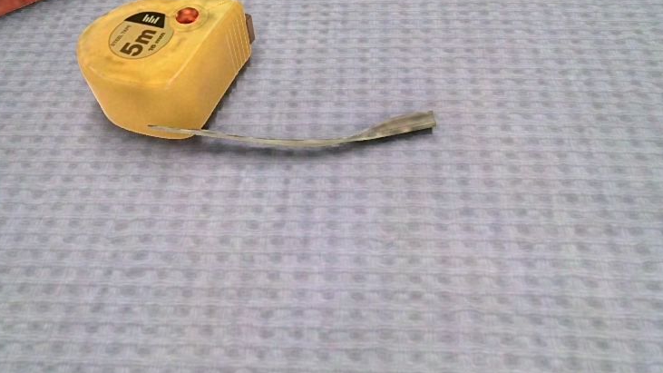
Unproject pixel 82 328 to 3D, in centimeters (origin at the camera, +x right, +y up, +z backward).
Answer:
(-9.7, -5.5, -19.2)

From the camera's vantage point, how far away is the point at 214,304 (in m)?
0.197

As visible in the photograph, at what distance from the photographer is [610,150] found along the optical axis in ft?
0.780

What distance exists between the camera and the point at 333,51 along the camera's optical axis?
0.924 feet

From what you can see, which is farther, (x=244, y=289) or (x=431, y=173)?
(x=431, y=173)

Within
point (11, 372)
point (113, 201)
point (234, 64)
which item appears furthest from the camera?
point (234, 64)

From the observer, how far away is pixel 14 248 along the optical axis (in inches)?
8.42

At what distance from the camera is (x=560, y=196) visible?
22.4cm

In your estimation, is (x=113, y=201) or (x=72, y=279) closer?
(x=72, y=279)

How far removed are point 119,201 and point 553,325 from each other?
188 millimetres

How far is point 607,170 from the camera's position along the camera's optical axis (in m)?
0.231

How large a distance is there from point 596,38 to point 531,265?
0.490ft

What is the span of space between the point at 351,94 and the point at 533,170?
0.094m

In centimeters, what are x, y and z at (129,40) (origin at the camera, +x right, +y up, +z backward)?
(-9.3, 6.7, -23.3)

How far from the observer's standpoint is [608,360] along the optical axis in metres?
0.183

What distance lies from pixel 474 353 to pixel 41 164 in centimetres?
21.2

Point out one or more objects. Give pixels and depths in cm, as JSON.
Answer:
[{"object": "yellow tape measure", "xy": [157, 46], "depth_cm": 23.0}]

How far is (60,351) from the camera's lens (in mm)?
187
